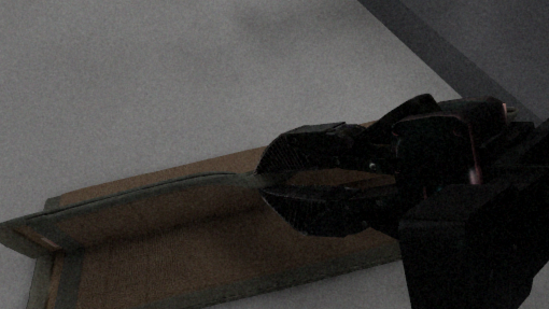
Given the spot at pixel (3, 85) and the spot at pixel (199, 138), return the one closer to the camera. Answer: spot at pixel (199, 138)
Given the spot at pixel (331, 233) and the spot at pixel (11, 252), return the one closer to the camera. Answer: spot at pixel (331, 233)
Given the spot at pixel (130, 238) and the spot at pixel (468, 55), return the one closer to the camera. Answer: spot at pixel (130, 238)
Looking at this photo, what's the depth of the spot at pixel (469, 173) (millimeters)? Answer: 296
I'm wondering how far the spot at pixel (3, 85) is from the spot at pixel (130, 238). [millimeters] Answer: 373
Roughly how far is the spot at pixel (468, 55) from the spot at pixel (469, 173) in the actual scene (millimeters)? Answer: 1853
